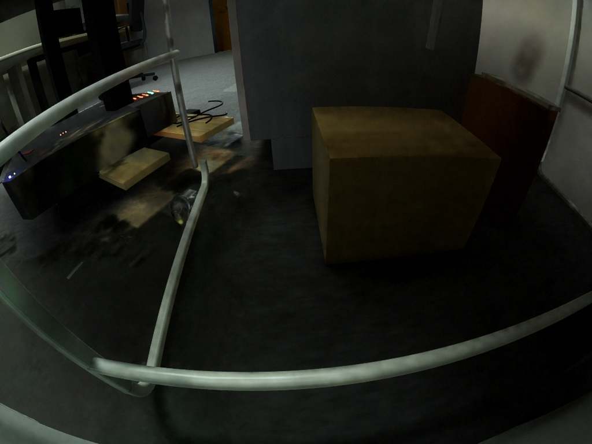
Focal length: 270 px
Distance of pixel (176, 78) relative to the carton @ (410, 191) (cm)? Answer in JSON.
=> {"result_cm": 51.8}
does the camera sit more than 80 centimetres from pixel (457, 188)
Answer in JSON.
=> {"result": false}
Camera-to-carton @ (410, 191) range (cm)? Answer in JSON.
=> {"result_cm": 38.3}
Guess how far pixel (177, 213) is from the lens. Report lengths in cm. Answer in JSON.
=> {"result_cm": 54.5}
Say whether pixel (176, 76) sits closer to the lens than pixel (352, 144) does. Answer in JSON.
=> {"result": false}
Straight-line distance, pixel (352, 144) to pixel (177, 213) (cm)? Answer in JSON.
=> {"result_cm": 38.6}
